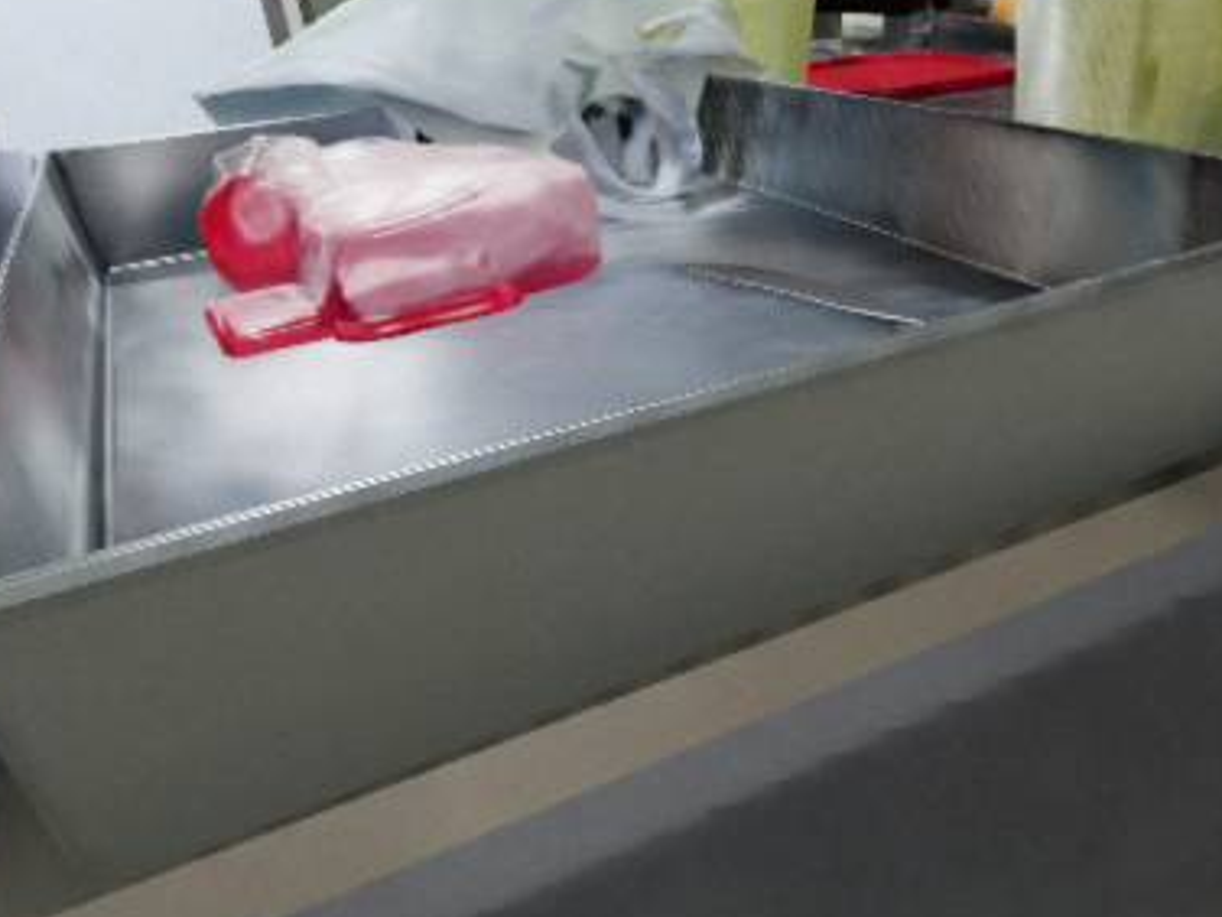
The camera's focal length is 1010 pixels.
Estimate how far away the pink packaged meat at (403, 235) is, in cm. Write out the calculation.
Physical size ≈ 14.6 cm
Opposite edges: (205, 250), (600, 222)
Apparent size = √((600 − 205)² + (250 − 222)²) = 396 px
Distance = focal length × physical size ÷ apparent size = 1010 × 14.6 ÷ 396 = 37.2 cm
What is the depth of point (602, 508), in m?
0.17
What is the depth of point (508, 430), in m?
0.28
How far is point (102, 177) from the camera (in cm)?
43.8
